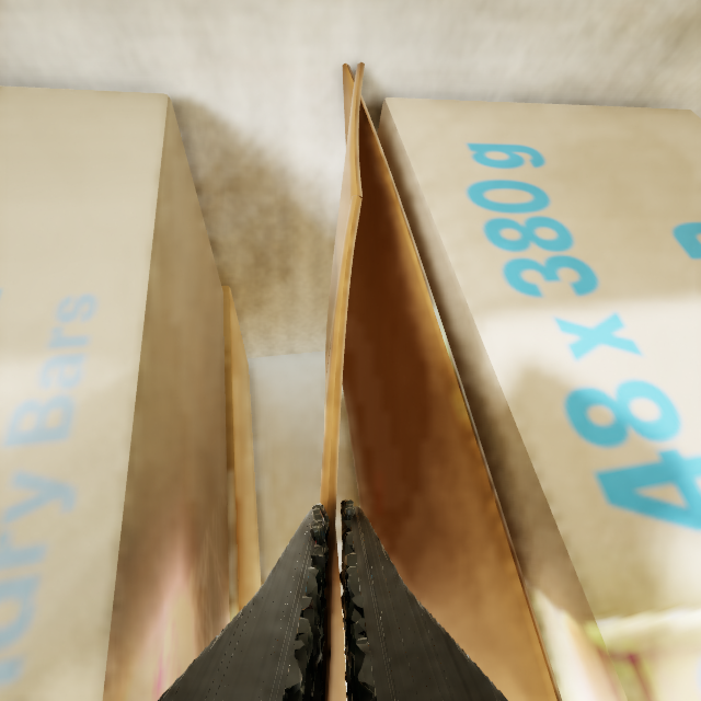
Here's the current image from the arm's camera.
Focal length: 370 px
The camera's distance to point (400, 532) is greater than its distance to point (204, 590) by 0.08 meters.
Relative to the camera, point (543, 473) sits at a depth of 0.11 meters.
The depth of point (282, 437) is 0.40 meters.
